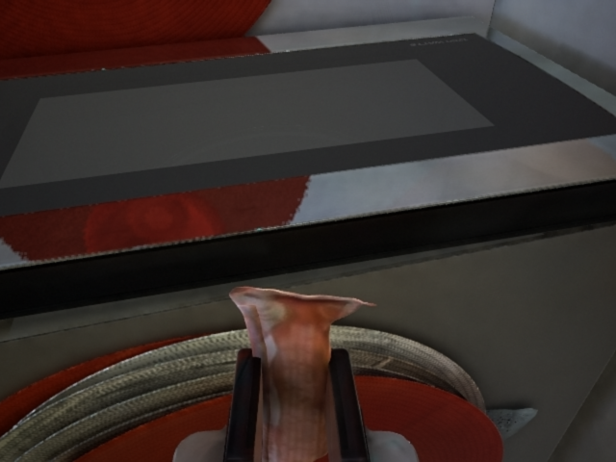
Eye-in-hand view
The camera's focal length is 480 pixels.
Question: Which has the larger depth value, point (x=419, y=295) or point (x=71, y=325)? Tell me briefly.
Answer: Point (x=419, y=295), by depth.

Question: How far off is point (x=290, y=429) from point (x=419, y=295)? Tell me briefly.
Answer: roughly 0.139 m

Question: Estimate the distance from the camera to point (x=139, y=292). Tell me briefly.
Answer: Approximately 0.222 m.

